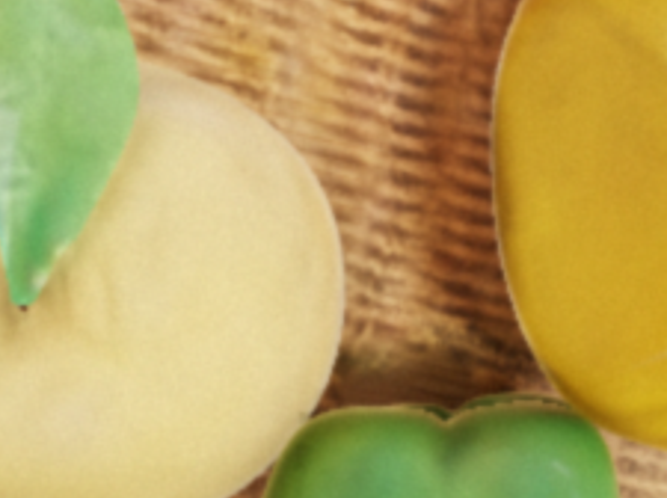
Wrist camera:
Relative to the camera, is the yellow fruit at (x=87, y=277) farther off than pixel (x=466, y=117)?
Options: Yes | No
No
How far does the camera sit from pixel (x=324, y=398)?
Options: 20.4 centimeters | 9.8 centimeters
20.4 centimeters
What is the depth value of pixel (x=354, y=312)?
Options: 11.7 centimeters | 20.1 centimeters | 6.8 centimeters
20.1 centimeters
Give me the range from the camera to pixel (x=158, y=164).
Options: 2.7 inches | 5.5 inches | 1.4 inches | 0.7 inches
5.5 inches
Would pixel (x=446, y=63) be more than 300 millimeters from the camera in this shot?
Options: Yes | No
No
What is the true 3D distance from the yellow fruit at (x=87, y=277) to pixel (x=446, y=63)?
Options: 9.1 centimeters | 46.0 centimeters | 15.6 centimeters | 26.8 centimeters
9.1 centimeters
